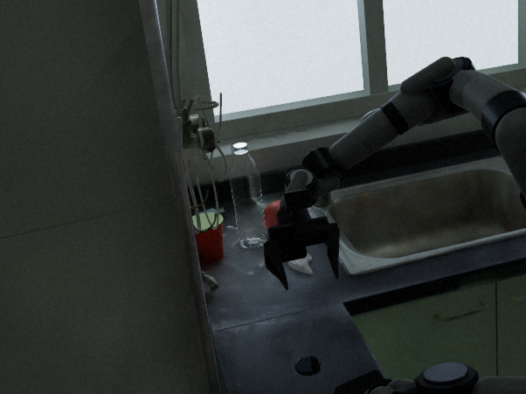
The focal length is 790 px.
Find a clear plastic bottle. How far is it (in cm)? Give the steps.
Location: (246, 218)
Opposite edges: (241, 154), (253, 248)
Apparent size = √((253 − 241)² + (248 − 154)²) = 95 px
Actual size ≈ 20.2 cm
Distance from the camera = focal length × actual size / apparent size = 790 × 20.2 / 95 = 168.0 cm
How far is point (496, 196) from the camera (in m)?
1.920
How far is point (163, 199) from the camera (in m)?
0.933
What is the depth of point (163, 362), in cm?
100.4
